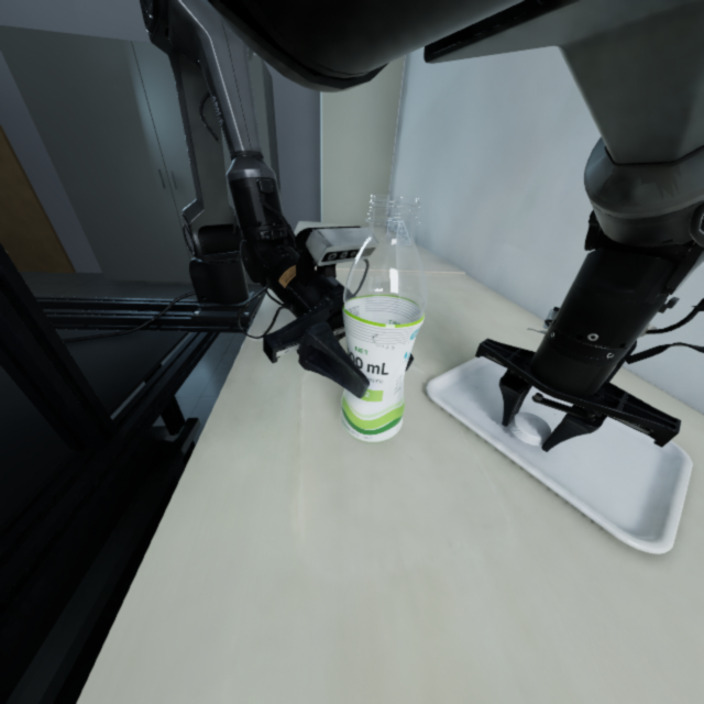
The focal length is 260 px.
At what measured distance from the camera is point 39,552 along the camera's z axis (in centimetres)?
21.9

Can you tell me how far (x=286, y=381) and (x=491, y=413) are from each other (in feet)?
0.96

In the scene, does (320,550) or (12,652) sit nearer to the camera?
(320,550)

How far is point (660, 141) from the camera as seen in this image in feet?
0.31

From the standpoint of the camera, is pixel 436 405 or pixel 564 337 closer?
pixel 564 337

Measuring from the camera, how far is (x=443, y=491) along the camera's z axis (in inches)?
10.13

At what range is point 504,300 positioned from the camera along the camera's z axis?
0.75 m

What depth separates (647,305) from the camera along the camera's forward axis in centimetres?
18.3

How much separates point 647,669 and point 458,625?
11.9 centimetres

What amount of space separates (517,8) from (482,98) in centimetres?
118.6

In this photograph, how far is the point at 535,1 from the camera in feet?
0.20

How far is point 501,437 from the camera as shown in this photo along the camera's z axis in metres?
0.32

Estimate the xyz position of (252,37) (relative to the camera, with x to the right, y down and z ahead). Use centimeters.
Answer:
(-2.1, -6.7, 5.4)

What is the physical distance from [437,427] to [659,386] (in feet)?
1.37

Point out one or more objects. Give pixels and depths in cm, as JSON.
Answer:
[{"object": "bottle cap", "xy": [526, 428], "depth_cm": 29.7}, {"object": "clear bottle", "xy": [393, 273], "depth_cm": 17.9}]

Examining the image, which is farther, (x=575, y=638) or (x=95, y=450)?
(x=95, y=450)

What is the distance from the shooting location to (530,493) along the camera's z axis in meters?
0.26

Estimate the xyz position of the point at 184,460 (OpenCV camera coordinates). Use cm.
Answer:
(-47.4, 30.6, 72.5)
